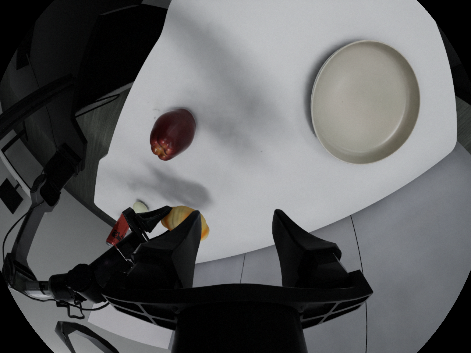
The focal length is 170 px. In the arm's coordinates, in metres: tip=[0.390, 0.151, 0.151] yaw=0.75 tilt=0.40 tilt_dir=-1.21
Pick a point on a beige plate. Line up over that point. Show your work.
Beige plate: pixel (356, 114)
Where the gripper would land: (253, 126)
Gap right in the picture: about 0.169 m
Gap up in the picture: about 0.051 m
Picture right, in the arm's axes = (cos(yaw), sin(yaw)) = (cos(0.75), sin(0.75)) = (0.732, 0.682)
Picture up, in the arm's axes = (-sin(yaw), cos(yaw)) = (-0.682, 0.732)
Move = gap right * picture right + gap up * picture up = 0.169 * (0.732, 0.682) + 0.051 * (-0.682, 0.732) = (0.089, 0.153) m
New position = tip + move = (0.390, 0.151) + (0.089, 0.153) = (0.479, 0.304) m
Distance to move = sqrt(0.089^2 + 0.153^2) = 0.177 m
Lined up already (within 0.02 m)? 0.177 >= 0.02, so no
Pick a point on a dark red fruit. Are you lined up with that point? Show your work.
Dark red fruit: pixel (163, 139)
Where the gripper would land: (253, 126)
Gap right in the picture: about -0.123 m
Gap up in the picture: about 0.010 m, ignoring height (the point only appears below the landing spot because of the viewpoint)
Picture right, in the arm's axes = (cos(yaw), sin(yaw)) = (cos(0.75), sin(0.75)) = (0.732, 0.682)
Picture up, in the arm's axes = (-sin(yaw), cos(yaw)) = (-0.682, 0.732)
Move = gap right * picture right + gap up * picture up = -0.123 * (0.732, 0.682) + 0.010 * (-0.682, 0.732) = (-0.097, -0.077) m
New position = tip + move = (0.390, 0.151) + (-0.097, -0.077) = (0.293, 0.074) m
Distance to move = sqrt((-0.097)^2 + (-0.077)^2) = 0.124 m
Lined up (within 0.02 m)? 0.124 >= 0.02, so no
